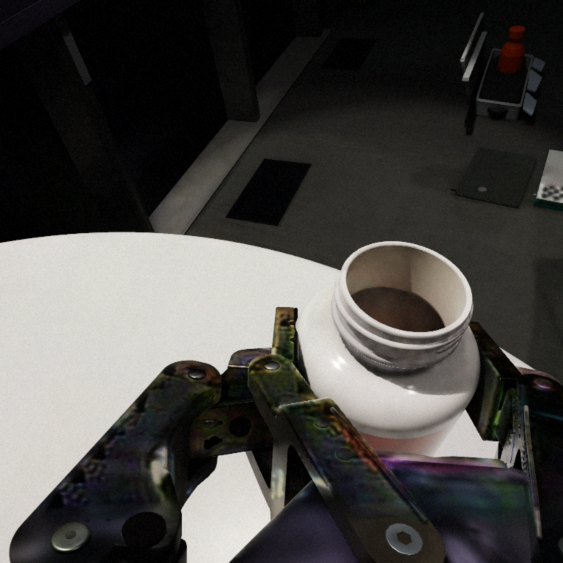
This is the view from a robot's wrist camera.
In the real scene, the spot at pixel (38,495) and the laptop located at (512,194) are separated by 202.1 cm, point to point.
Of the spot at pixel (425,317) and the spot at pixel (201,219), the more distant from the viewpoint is the spot at pixel (201,219).
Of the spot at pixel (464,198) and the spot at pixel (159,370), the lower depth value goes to the spot at pixel (159,370).
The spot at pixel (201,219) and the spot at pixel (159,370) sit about 184.0 cm from each other.
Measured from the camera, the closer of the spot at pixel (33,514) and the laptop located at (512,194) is the spot at pixel (33,514).
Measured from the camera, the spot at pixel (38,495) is 25.8 cm away.
